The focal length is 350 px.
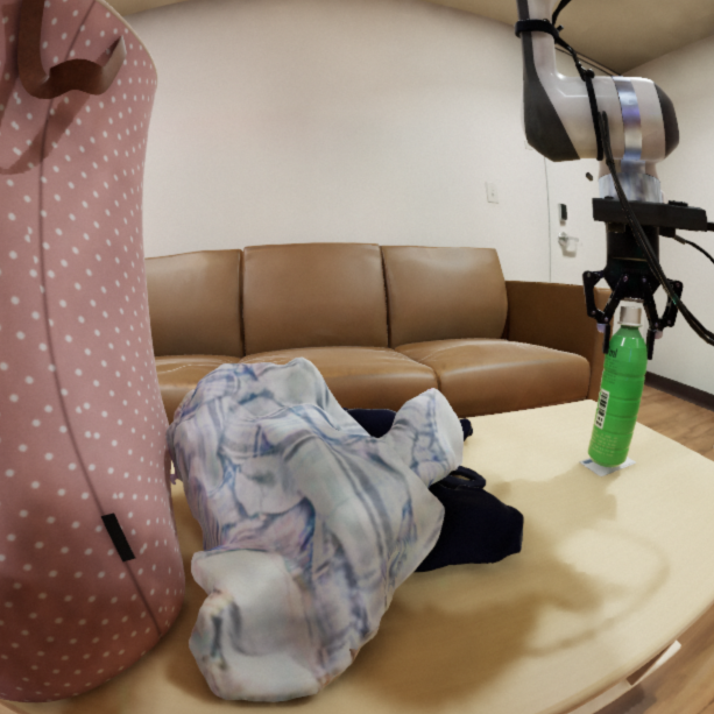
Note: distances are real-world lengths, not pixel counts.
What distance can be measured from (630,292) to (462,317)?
1.124m

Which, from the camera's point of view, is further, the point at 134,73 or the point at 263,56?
the point at 263,56

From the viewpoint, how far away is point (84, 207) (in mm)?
164

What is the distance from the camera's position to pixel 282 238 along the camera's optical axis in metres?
1.509

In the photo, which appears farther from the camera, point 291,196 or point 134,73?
point 291,196

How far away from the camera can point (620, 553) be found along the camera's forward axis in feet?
0.785

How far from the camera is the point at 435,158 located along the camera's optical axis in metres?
1.532

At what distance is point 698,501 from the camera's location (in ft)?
0.879

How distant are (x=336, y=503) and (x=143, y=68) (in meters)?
0.377

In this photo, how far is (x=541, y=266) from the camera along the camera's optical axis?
1746mm

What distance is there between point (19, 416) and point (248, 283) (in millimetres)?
1297

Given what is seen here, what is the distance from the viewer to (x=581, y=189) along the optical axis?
1.688 m

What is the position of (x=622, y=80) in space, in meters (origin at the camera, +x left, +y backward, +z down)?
(-0.265, -0.200, -0.273)

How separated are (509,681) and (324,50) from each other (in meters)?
2.138

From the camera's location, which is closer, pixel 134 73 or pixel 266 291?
pixel 134 73

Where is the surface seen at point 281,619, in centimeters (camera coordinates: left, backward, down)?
(4.6, -17.1, 16.1)

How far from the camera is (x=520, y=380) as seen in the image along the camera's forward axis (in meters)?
0.955

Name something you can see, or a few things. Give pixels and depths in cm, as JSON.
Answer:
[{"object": "green bottle", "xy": [622, 358], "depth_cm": 34.7}]
